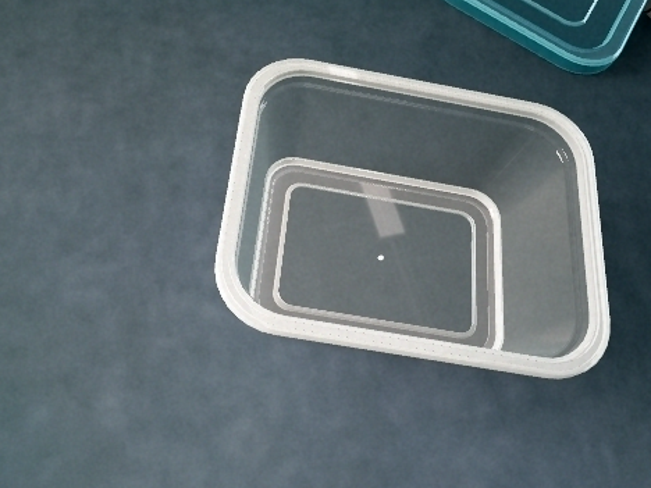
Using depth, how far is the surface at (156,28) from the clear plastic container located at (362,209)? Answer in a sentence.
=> I'd say 6 inches.
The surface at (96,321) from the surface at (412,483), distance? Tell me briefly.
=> Best guess: 6 inches.
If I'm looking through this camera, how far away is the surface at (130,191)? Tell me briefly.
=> Depth: 11 inches.
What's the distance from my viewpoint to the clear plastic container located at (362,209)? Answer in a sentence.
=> The depth is 12 inches.
